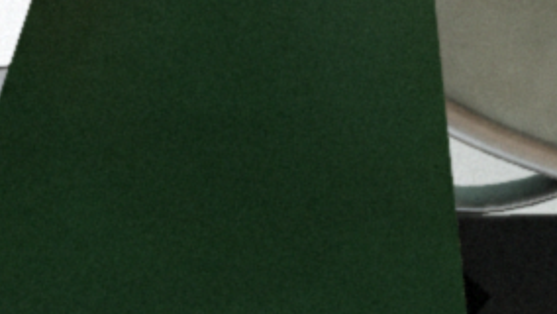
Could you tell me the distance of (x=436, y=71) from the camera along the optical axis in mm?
88

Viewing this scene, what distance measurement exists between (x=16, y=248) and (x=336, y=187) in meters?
0.017

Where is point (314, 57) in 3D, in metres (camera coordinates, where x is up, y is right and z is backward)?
(0.006, 0.002, -0.089)

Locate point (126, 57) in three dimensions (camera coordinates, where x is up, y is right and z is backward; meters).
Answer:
(0.006, -0.009, -0.090)

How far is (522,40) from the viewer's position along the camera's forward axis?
0.498 feet

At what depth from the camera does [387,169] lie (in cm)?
8.0

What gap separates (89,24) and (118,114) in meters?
0.010

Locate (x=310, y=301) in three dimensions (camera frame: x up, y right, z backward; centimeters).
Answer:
(-0.7, 0.2, -7.1)

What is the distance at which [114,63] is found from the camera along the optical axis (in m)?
0.089

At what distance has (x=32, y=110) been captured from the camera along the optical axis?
0.085 metres

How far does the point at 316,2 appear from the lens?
3.71 inches

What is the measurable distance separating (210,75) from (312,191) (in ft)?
0.042

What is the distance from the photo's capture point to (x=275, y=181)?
7.9cm

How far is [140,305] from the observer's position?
0.072 meters

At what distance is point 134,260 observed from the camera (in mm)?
74

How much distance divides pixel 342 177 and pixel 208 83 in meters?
0.012
